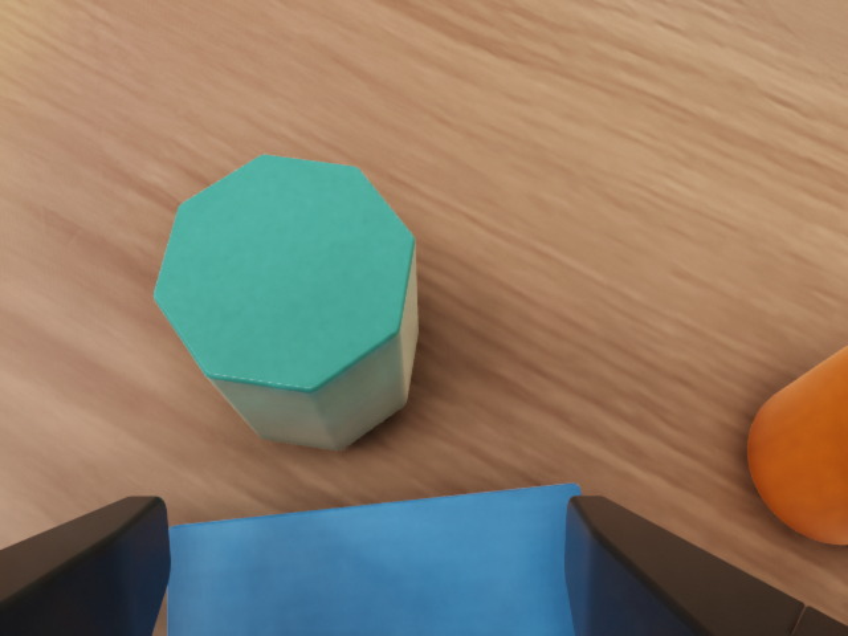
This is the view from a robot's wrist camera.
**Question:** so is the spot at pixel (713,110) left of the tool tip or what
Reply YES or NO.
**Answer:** NO

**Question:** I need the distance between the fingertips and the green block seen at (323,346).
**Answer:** approx. 2.7 cm

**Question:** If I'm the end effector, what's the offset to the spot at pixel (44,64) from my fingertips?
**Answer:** left 7.5 cm / up 5.9 cm / forward 9.7 cm

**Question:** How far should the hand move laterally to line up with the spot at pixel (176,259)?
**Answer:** left 2.8 cm

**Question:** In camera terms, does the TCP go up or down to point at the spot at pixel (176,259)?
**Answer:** up

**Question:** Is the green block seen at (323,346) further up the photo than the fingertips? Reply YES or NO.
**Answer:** YES

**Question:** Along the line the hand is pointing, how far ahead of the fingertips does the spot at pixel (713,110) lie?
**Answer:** approx. 9.0 cm

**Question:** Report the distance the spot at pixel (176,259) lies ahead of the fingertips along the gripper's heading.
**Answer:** approx. 2.6 cm

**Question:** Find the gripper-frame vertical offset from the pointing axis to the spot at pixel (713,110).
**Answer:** up 5.0 cm

